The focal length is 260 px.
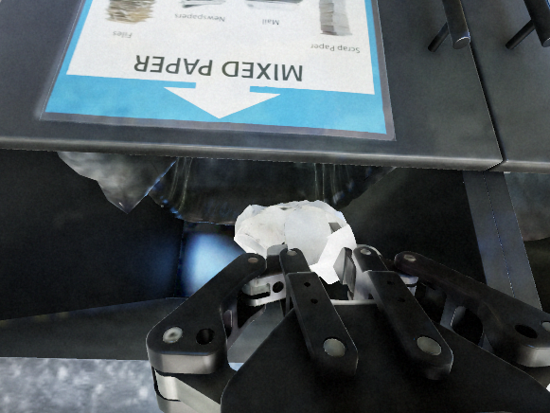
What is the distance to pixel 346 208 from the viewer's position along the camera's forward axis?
1.792ft

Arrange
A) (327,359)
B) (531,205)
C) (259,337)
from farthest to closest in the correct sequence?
(531,205), (259,337), (327,359)

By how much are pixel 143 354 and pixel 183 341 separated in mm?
113

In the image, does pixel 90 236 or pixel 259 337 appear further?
pixel 90 236

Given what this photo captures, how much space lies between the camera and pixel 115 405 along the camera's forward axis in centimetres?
14.1

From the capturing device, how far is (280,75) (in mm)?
225

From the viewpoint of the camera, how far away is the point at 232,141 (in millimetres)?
206

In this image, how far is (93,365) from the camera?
145 mm

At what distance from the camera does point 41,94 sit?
0.208 meters

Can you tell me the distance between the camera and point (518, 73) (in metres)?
0.246

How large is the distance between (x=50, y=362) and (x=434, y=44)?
1.240 feet

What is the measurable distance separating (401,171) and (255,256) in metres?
0.286

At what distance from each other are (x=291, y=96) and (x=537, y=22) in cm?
22.5

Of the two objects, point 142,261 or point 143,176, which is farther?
point 142,261

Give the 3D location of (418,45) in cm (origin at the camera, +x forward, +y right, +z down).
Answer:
(25.0, 14.0, -15.6)

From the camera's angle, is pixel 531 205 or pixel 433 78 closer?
pixel 433 78

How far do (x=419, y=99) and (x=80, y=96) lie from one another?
0.954ft

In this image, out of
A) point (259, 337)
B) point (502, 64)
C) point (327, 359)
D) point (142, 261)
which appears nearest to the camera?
point (327, 359)

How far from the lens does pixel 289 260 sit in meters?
0.116

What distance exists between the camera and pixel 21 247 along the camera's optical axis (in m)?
0.255

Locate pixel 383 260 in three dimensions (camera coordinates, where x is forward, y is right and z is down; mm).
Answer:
(129, 53, 26)

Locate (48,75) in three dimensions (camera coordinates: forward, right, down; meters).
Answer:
(0.213, -0.193, -0.112)

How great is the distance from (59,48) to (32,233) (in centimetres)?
18.6
